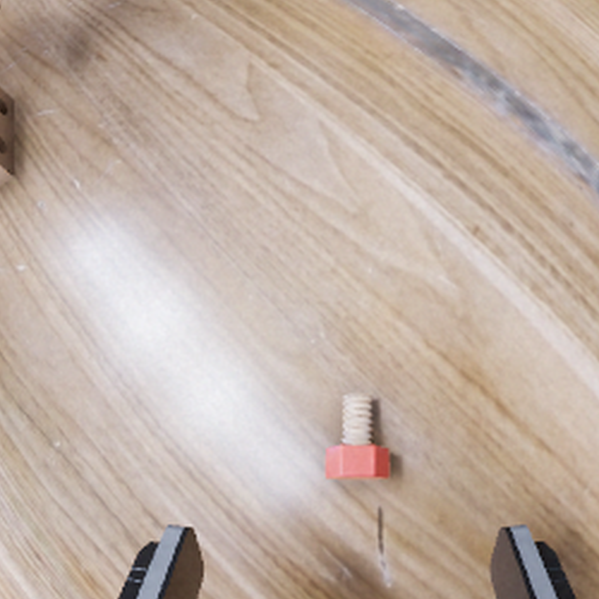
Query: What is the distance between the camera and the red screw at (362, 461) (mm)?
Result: 168
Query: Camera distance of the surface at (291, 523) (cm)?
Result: 18.7
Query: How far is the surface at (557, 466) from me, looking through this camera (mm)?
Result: 179
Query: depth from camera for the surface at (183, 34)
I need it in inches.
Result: 9.7
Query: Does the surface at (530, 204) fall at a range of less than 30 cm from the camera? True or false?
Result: True
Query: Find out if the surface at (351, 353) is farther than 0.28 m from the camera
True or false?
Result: False
